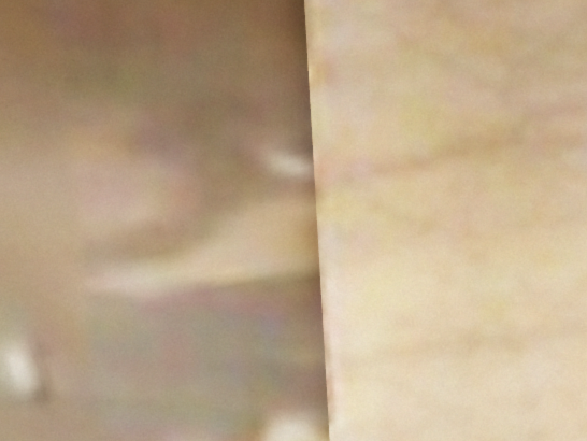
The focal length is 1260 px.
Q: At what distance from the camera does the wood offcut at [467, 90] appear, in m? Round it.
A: ~0.20 m.
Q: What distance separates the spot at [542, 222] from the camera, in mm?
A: ~199 mm.
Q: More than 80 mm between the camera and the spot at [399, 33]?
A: Yes.
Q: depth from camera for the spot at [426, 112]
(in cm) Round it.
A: ~20 cm.
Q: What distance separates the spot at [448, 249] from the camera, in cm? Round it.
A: ~20 cm.
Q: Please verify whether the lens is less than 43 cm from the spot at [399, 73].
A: Yes.
